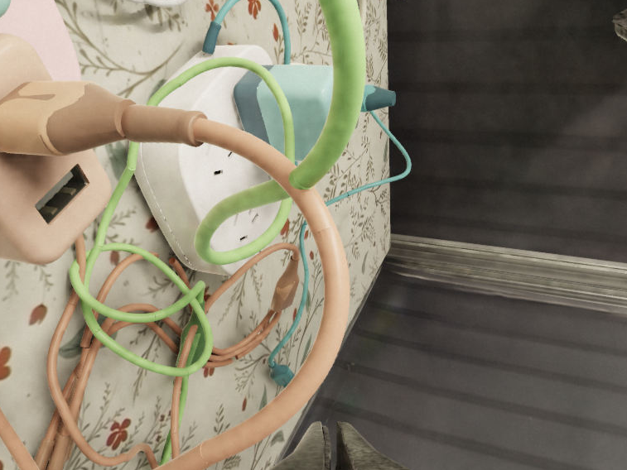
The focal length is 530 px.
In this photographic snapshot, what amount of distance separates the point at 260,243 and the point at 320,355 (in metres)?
0.08

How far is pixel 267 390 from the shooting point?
0.39 m

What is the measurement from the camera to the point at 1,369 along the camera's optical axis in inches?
7.34

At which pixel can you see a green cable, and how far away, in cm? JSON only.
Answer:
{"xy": [204, 338], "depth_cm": 26.8}

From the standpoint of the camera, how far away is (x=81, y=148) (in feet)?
0.28

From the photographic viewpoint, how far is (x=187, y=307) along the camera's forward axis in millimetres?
287

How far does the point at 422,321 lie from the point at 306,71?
1.469 feet

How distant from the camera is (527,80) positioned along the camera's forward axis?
0.58 meters

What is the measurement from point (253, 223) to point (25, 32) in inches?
5.92

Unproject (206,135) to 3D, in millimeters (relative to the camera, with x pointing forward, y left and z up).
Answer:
(77, 16, 15)

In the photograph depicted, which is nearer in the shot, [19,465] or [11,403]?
[19,465]

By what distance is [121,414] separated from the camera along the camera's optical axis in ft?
0.81

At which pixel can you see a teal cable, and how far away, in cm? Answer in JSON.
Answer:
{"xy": [282, 371], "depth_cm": 38.5}

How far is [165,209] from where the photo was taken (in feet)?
0.78

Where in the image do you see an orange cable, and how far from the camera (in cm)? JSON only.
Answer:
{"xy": [194, 132], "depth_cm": 7.8}

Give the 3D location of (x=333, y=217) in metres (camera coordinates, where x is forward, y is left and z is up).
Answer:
(0.481, -0.018, 0.016)

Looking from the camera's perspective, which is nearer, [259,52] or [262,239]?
[262,239]

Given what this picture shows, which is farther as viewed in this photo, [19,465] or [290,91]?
[290,91]

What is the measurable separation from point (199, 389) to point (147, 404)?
1.81 inches

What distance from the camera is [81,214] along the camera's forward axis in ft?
0.37
